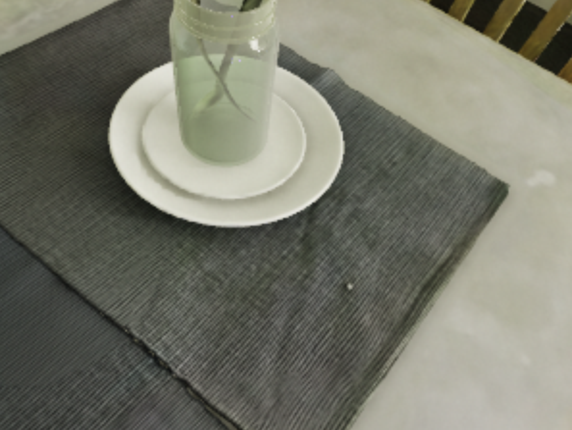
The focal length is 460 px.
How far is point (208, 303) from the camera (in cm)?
34.3
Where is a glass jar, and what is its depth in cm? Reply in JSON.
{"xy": [235, 124], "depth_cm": 34.8}
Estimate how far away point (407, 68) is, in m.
0.513
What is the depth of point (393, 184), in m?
0.424
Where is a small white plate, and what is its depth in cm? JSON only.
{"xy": [201, 182], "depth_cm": 37.7}
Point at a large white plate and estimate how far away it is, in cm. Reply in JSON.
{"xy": [155, 191], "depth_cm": 36.3}
